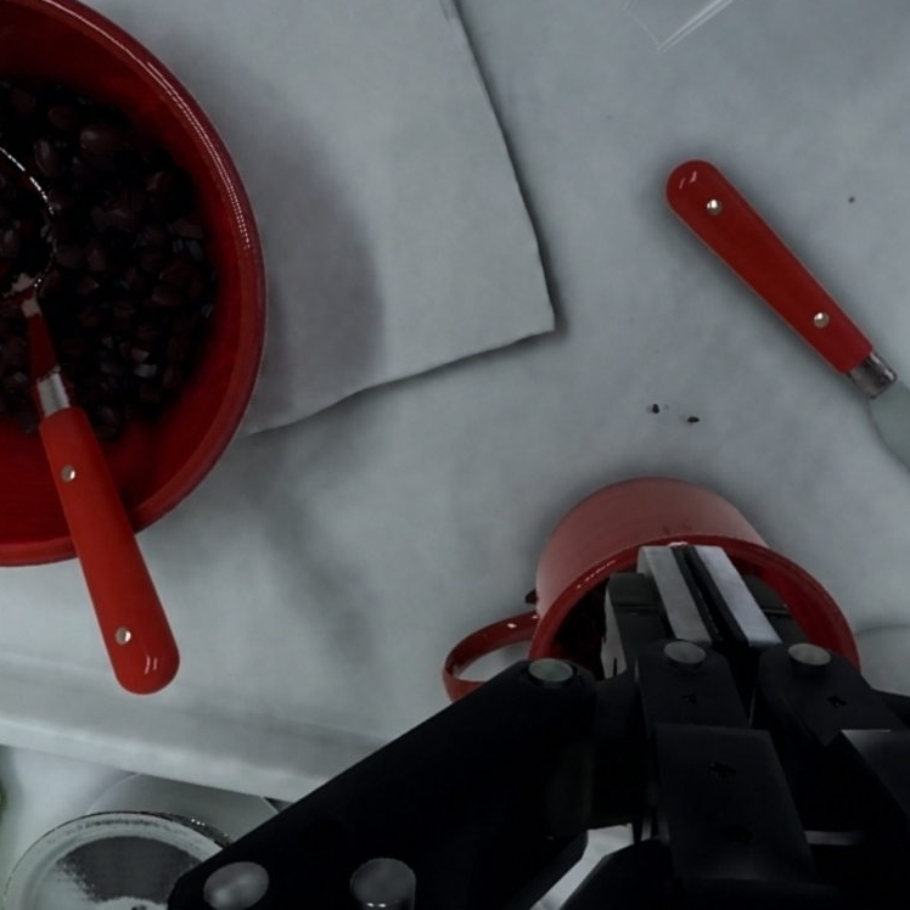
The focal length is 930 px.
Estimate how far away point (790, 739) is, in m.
0.112
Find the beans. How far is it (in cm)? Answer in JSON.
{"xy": [159, 338], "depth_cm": 30.4}
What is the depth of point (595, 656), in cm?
33.0
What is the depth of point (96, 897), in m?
0.330
